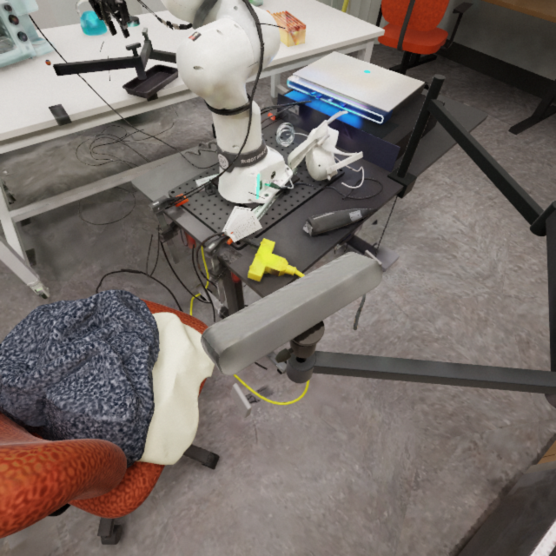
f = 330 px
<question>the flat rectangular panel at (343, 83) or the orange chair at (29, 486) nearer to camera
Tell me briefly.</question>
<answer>The orange chair is closer to the camera.</answer>
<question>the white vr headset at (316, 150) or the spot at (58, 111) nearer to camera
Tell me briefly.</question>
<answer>The white vr headset at (316, 150) is closer to the camera.</answer>
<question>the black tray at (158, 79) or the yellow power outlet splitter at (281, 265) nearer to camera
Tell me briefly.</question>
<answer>The yellow power outlet splitter is closer to the camera.</answer>
